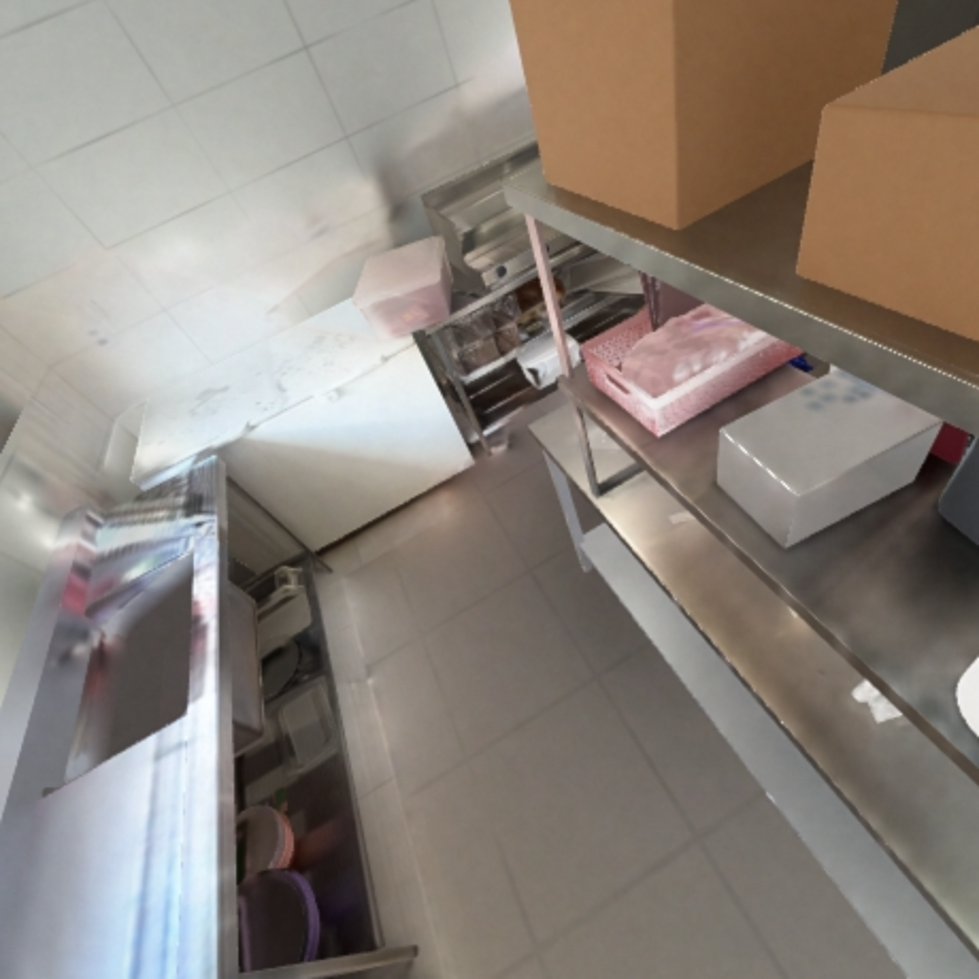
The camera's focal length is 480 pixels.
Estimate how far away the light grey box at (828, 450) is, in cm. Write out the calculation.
Actual span ≈ 18.3 cm
Edges: (797, 389), (859, 509)
Span in the image = √((859 − 797)² + (509 − 389)²) = 135 px
Depth = focal length × actual span / span in the image = 480 × 18.3 / 135 = 65.1 cm
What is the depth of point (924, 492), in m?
0.654
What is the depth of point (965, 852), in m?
0.722
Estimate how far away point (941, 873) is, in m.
0.715
